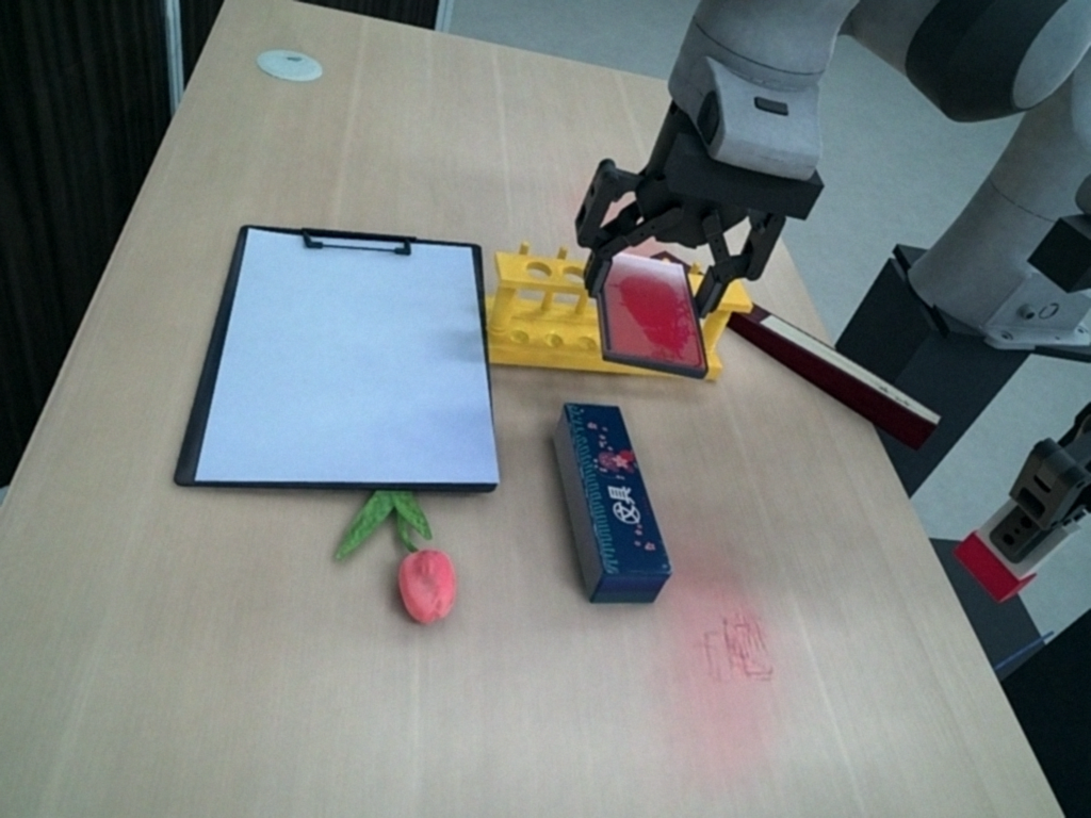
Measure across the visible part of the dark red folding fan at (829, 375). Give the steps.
Actual span ≈ 4.3 cm
Endpoints: (821, 389), (843, 354)
Span in pixels = √((843 - 821)² + (389 - 354)²) = 41 px
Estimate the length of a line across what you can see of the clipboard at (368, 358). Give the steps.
Actual span ≈ 22.2 cm
Endpoints: (205, 355), (489, 361)
Span in pixels = √((489 - 205)² + (361 - 355)²) = 284 px
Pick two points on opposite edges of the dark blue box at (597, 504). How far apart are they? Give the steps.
Actual span ≈ 6.1 cm
Endpoints: (569, 511), (647, 494)
Span in pixels = √((647 - 569)² + (511 - 494)²) = 80 px
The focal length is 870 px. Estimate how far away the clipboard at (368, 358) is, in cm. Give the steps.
Depth = focal length · actual span / span in pixels = 870 · 22.2 / 284 = 68.0 cm
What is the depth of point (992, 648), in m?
1.371
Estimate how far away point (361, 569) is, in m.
0.579
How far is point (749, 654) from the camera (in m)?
0.608
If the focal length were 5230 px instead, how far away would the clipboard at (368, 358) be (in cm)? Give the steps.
Depth = focal length · actual span / span in pixels = 5230 · 22.2 / 284 = 408.8 cm
